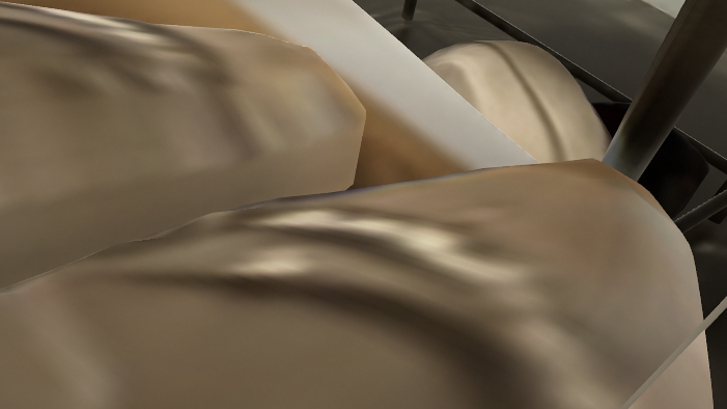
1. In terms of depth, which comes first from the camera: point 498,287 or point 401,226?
point 498,287
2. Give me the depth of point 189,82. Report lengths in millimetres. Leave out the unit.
119
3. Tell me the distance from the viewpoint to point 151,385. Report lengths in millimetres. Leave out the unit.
74
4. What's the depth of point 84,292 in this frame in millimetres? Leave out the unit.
93
